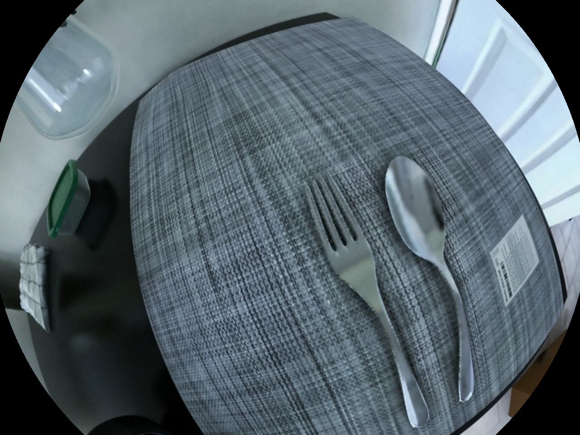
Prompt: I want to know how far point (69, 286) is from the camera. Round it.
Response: 0.14 m

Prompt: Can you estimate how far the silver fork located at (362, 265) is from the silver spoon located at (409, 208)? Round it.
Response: 0.04 m

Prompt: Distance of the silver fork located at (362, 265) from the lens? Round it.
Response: 0.10 m

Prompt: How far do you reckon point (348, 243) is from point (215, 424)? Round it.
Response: 0.15 m

